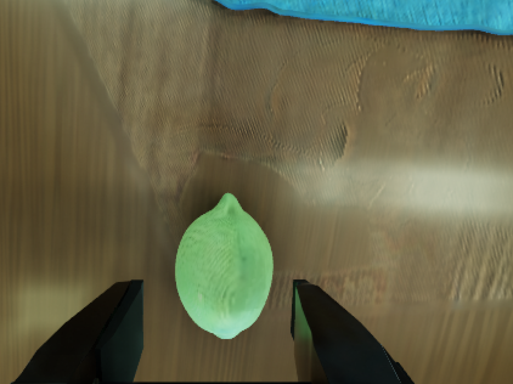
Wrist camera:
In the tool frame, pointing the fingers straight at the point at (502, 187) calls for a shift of 15 cm right and 4 cm up.
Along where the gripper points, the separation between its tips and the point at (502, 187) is 5 cm.
